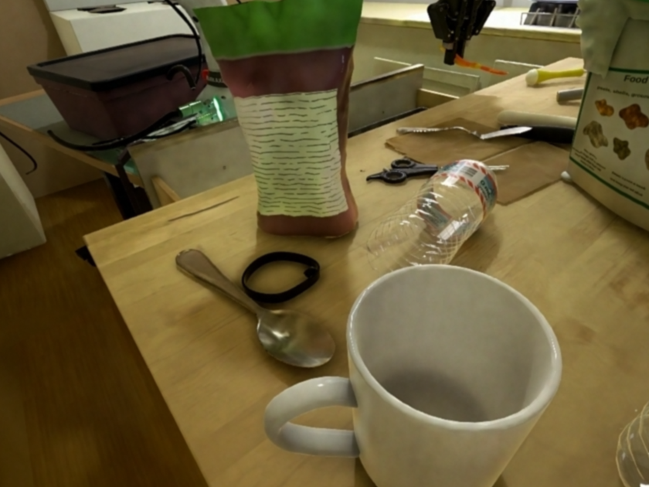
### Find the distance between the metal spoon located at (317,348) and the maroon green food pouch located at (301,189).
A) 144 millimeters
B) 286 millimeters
A

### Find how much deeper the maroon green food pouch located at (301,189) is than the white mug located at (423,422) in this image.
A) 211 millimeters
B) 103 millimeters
A

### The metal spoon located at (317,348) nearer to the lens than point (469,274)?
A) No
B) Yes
A

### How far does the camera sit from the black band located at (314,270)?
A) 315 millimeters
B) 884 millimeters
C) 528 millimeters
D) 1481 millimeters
A

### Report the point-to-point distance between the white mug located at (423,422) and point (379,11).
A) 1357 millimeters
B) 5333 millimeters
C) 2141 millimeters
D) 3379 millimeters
C

